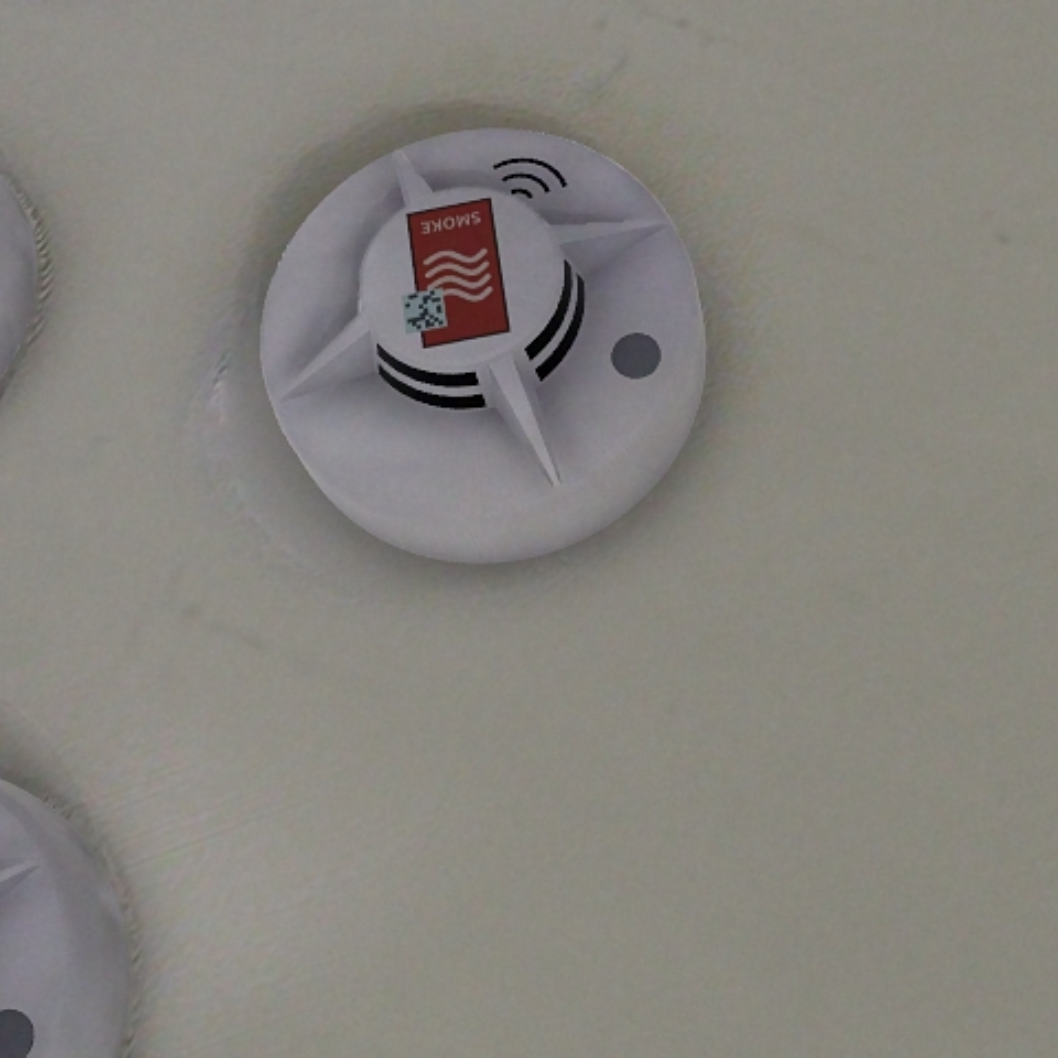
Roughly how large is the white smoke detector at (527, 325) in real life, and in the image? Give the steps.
Physical size ≈ 9.3 cm
Endpoints: (291, 444), (685, 246)
Apparent size = √((685 - 291)² + (444 - 246)²) = 441 px
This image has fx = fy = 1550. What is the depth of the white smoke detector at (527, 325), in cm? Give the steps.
Distance = focal length · physical size / apparent size = 1550 · 9.3 / 441 = 32.7 cm
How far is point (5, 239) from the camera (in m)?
0.362
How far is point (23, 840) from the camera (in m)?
0.300
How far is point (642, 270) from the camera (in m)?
0.328
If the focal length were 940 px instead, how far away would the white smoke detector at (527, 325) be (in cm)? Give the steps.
Distance = focal length · physical size / apparent size = 940 · 9.3 / 441 = 19.8 cm
